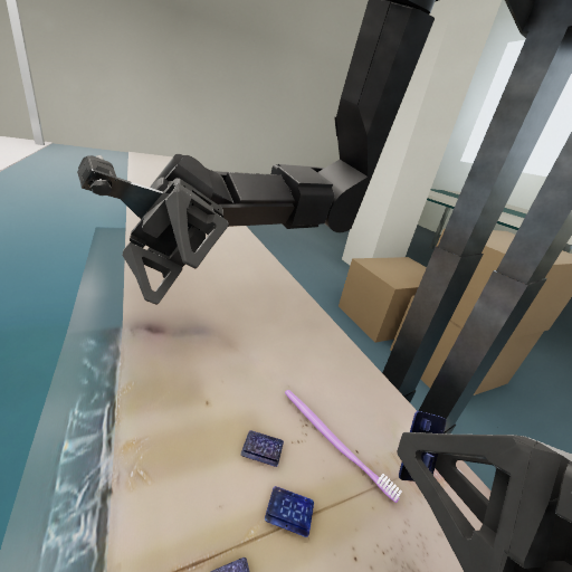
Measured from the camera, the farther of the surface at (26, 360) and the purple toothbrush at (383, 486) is the surface at (26, 360).
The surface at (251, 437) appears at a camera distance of 34.9 centimeters.
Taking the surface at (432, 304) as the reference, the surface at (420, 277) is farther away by 138.0 centimeters.
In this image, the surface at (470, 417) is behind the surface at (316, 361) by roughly 93.2 centimeters.
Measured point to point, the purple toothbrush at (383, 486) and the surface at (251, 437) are 15.3 centimeters apart.
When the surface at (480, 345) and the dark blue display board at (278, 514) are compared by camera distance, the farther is the surface at (480, 345).
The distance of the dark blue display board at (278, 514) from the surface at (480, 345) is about 37.5 centimeters.
